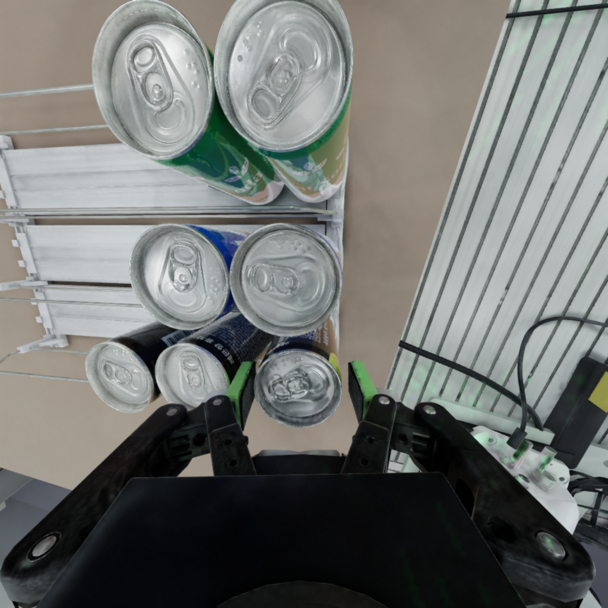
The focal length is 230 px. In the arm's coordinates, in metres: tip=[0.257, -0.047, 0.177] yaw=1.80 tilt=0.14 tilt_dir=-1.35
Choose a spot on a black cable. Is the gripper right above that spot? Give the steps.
Black cable: pixel (446, 361)
Going straight down, the gripper lands at: (314, 326)
Offset right in the image: about 0.185 m
Offset up in the image: about -0.085 m
Image right, in the arm's axes = (cos(yaw), sin(yaw)) = (cos(1.80), sin(1.80)) = (-0.227, 0.974)
Image up, in the arm's axes = (-sin(yaw), cos(yaw)) = (-0.974, -0.227)
Move = offset right * image right + offset up * image up = 0.185 * (-0.227, 0.974) + (-0.085) * (-0.974, -0.227) = (0.041, 0.199) m
New position = tip + move = (0.257, -0.047) + (0.041, 0.199) = (0.298, 0.152) m
Distance to move = sqrt(0.041^2 + 0.199^2) = 0.203 m
Lined up (within 0.02 m)? 0.203 >= 0.02, so no
